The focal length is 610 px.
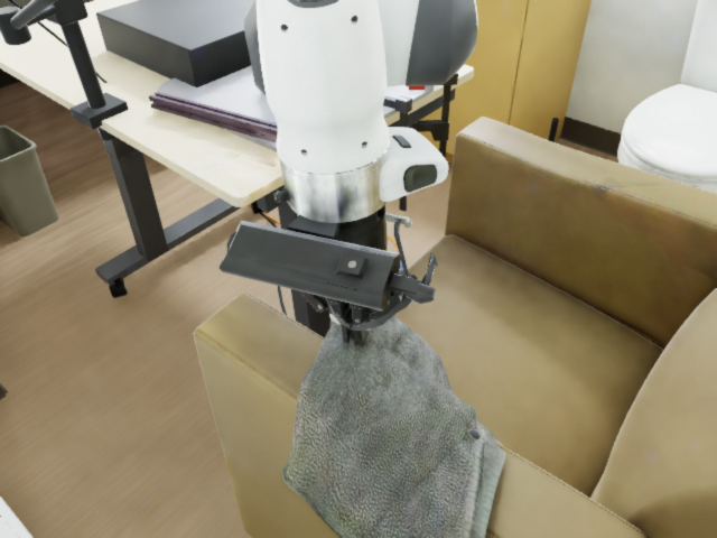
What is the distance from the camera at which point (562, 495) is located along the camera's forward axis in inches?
24.56

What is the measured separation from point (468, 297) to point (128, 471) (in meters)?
0.914

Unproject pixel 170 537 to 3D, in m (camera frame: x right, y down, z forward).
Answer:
(-0.409, 0.584, 1.318)

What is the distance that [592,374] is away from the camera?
1.051 meters

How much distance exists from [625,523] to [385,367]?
283mm

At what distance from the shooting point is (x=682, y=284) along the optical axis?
105.0 centimetres

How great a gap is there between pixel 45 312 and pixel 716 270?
176.4 centimetres

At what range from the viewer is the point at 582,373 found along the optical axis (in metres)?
1.048

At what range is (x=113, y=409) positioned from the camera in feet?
5.155

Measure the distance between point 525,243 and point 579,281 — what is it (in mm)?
128

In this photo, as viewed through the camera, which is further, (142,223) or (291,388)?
(142,223)

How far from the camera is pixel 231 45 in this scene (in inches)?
50.73

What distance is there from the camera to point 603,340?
3.664ft

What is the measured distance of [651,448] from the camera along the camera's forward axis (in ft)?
2.163

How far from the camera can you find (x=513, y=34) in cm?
186.2

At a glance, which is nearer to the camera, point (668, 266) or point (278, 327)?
point (278, 327)

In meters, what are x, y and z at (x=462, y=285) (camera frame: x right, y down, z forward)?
(0.203, 0.032, 1.186)

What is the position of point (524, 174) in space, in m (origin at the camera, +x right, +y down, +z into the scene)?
(0.311, -0.177, 1.134)

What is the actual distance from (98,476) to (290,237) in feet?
4.068

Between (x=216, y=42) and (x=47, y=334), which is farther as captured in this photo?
(x=47, y=334)

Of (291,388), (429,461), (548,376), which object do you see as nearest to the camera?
(429,461)

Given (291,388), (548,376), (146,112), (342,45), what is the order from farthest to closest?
(146,112) → (548,376) → (291,388) → (342,45)

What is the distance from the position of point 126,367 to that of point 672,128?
1675mm
